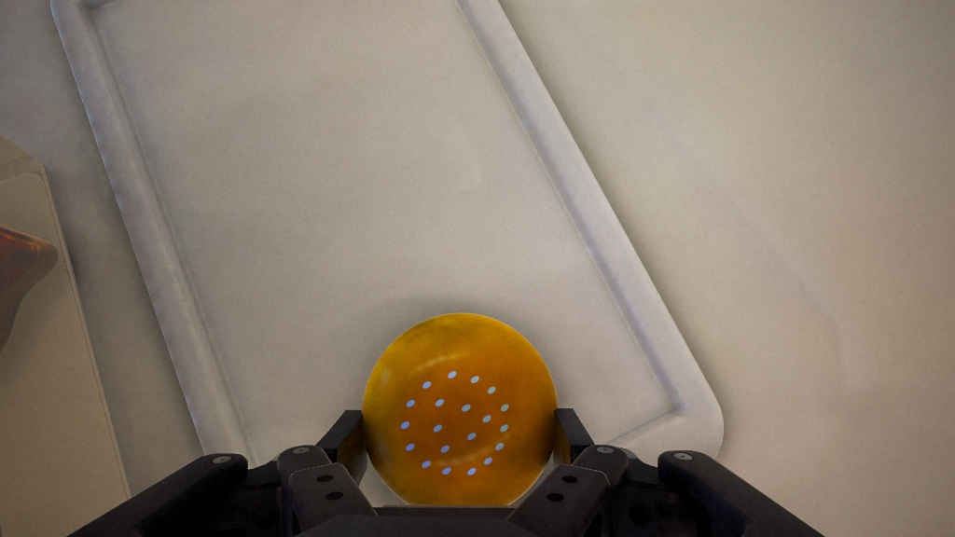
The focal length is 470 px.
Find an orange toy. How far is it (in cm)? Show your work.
Location: (451, 421)
Opposite edges: (361, 409), (555, 409)
Size in pixels = 555 − 361 = 194 px
Actual size ≈ 6.8 cm
Depth = focal length × actual size / size in pixels = 470 × 6.8 / 194 = 16.5 cm
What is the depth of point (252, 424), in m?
0.196
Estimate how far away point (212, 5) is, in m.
0.231
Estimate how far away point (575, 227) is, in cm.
20.7
